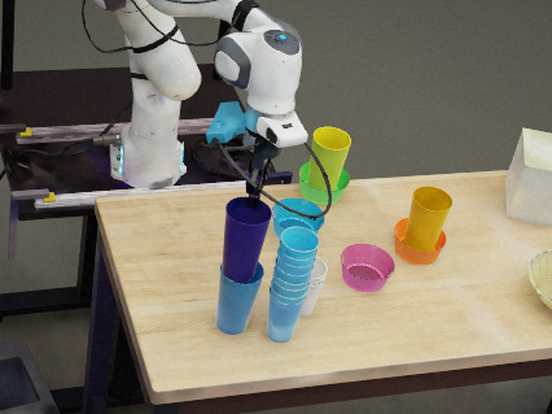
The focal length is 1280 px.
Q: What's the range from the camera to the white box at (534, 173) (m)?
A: 2.96 metres
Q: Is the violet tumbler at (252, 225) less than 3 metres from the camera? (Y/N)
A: Y
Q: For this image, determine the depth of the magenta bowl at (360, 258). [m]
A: 2.82 metres
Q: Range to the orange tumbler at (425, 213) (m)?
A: 2.77 metres
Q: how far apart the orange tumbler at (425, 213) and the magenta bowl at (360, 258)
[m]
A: 0.18 metres
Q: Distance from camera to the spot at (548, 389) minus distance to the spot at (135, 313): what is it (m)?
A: 1.40 metres
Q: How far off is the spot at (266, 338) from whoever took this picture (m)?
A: 2.60 metres
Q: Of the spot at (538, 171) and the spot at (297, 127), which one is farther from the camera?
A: The spot at (538, 171)
